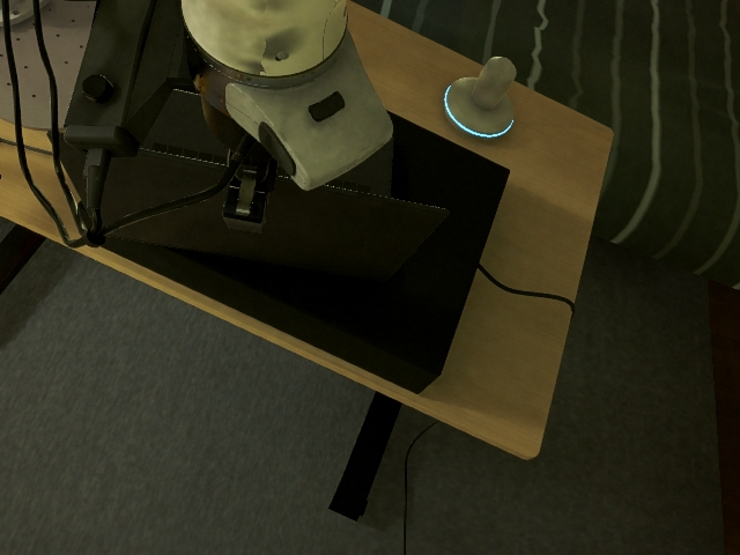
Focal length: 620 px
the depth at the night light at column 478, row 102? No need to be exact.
1.03 meters
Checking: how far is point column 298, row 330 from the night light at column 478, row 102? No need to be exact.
0.51 meters
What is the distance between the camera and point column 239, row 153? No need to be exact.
0.36 meters
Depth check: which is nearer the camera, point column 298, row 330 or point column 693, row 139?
point column 298, row 330
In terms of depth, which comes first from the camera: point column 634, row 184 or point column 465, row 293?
point column 465, row 293
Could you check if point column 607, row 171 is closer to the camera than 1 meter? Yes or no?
no
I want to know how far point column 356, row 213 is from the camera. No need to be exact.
0.57 meters
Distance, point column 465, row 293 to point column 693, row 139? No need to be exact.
1.60 meters
